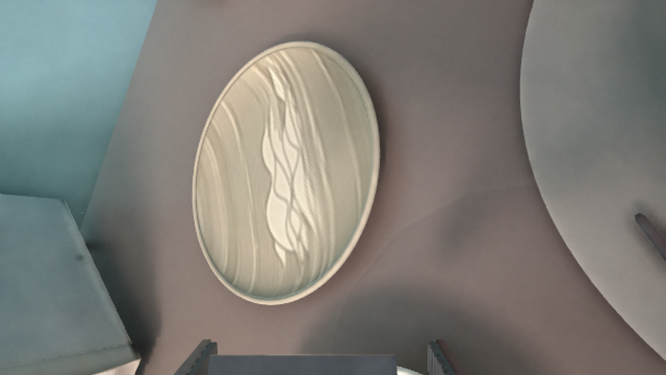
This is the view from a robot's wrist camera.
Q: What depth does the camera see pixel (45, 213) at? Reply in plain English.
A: Pixel (45, 213) lies at roughly 49.3 cm from the camera.
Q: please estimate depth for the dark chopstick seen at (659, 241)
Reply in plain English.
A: The camera is separated from the dark chopstick seen at (659, 241) by 15.2 cm.
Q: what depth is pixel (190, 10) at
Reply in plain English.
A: The camera is separated from pixel (190, 10) by 43.8 cm.
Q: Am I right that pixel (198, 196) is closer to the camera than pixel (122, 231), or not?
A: yes
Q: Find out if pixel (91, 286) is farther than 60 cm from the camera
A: no
